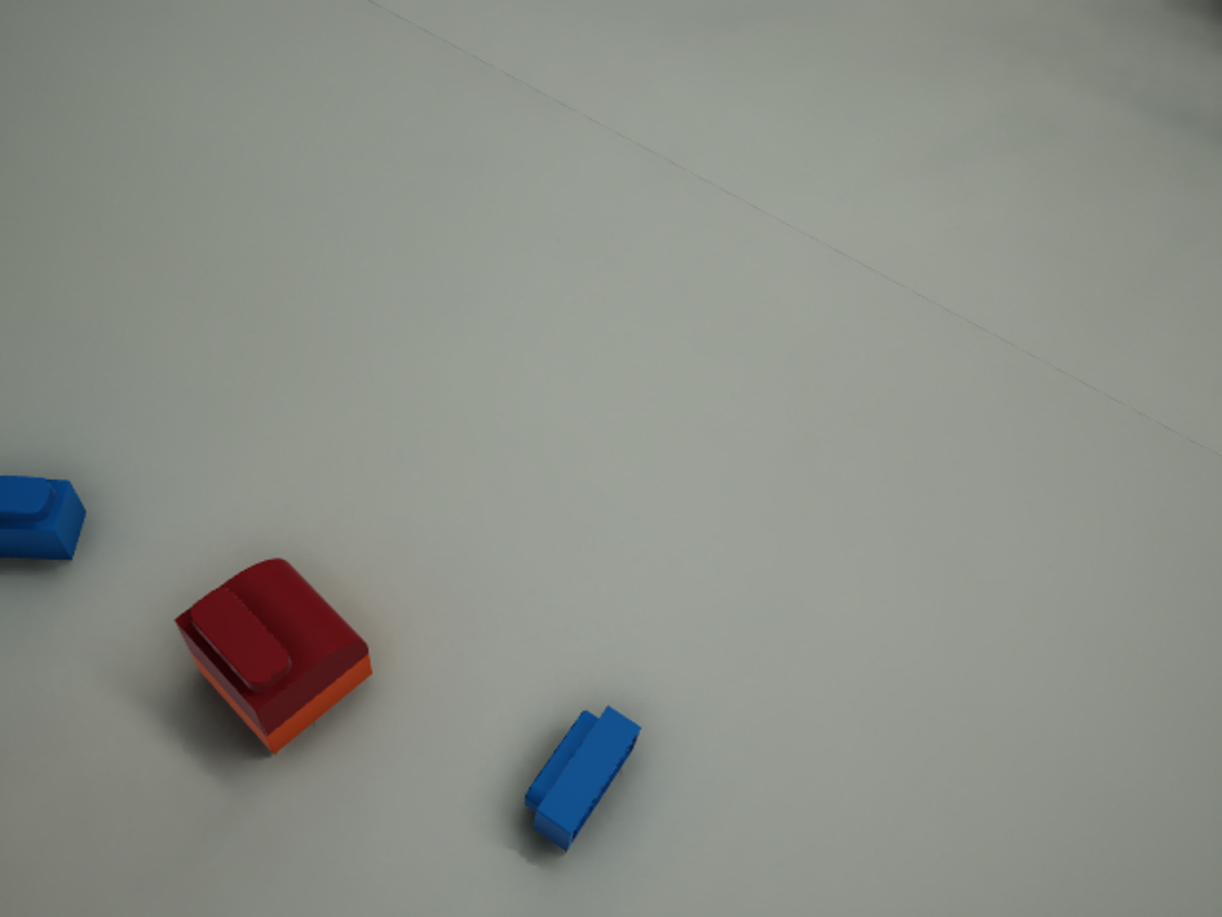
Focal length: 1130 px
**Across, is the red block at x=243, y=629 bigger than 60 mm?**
no

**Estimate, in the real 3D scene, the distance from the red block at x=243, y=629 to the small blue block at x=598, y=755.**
87 mm

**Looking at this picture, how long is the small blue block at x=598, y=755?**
34 mm

